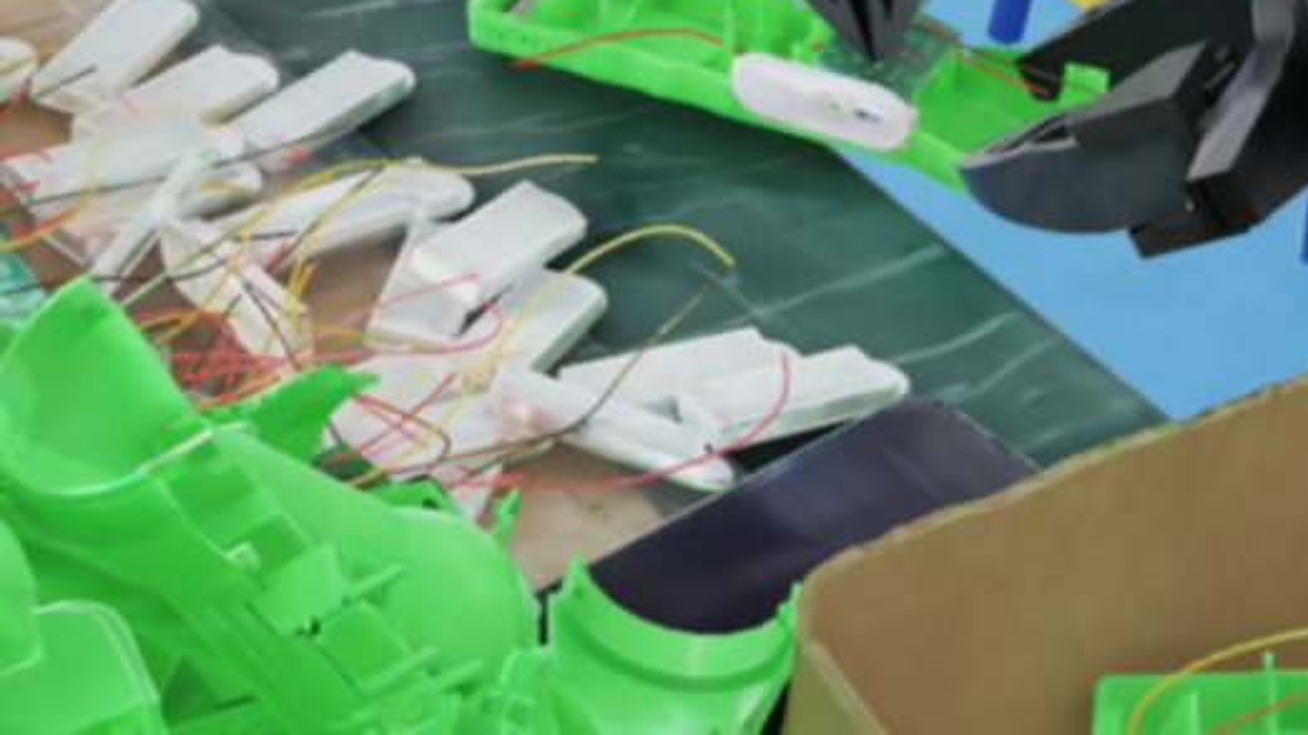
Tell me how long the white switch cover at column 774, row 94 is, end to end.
5.0 cm
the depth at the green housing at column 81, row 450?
70.7 cm
